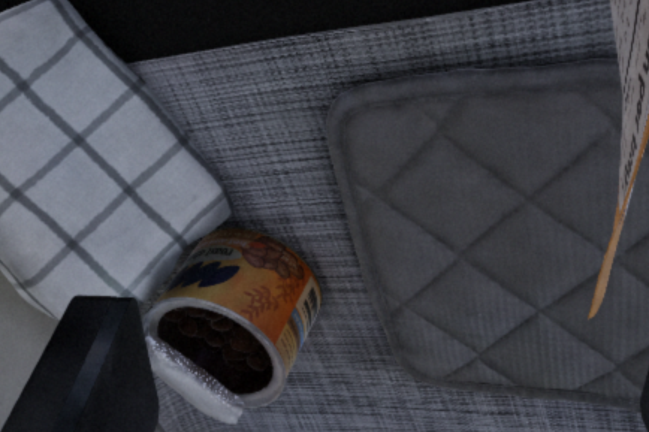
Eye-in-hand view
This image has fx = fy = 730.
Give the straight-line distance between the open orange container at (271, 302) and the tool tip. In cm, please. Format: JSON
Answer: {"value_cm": 29.8}
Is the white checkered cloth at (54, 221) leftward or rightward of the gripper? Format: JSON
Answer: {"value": "left"}
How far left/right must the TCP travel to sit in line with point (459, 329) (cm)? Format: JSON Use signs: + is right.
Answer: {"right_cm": 4.8}
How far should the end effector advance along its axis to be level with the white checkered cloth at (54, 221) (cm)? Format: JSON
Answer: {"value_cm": 22.6}
